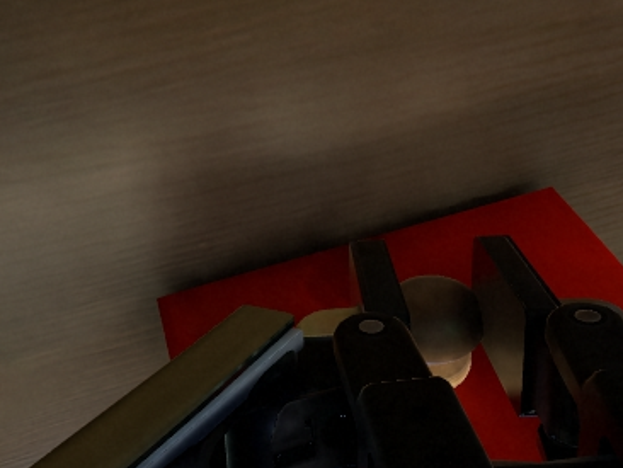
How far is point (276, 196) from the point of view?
0.20 m

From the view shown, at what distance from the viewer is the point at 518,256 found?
155 millimetres

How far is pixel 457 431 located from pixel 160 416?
0.118 feet

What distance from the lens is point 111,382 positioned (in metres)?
0.23

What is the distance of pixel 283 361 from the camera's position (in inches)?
4.54

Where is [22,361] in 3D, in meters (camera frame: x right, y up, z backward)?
(-0.078, -0.035, -0.211)

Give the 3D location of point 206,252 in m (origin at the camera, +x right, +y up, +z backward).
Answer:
(-0.028, -0.005, -0.204)

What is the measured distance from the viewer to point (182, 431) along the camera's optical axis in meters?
0.10

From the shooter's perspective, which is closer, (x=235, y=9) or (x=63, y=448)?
(x=63, y=448)

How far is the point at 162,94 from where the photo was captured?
0.540ft

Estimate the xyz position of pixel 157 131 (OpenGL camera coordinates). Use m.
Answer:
(-0.034, 0.023, -0.171)

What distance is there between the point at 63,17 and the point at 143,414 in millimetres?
84

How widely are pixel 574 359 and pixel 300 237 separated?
4.22 inches

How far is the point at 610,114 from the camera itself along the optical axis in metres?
0.22

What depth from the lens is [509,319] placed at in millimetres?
143

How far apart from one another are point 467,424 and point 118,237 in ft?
0.39

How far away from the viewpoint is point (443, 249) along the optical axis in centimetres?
20.6

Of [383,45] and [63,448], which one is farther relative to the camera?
[383,45]

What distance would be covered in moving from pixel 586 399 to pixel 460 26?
0.328 ft

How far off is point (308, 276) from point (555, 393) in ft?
0.28
